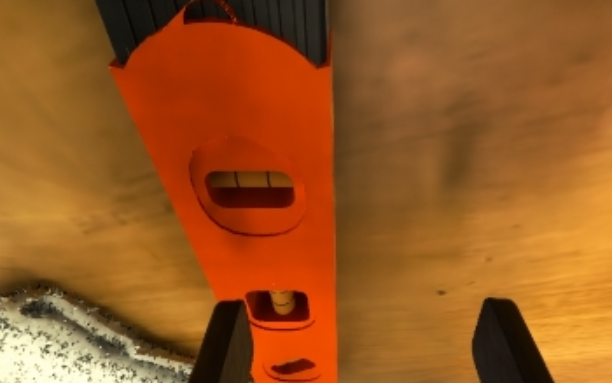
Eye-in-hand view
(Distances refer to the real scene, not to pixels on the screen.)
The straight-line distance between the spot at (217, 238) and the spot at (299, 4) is 67 mm.
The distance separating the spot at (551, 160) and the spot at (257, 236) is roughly 87 mm.
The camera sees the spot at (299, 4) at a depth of 65 mm.
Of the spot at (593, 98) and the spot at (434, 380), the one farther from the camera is the spot at (434, 380).
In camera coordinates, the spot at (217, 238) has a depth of 110 mm.
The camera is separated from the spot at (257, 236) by 108 mm.
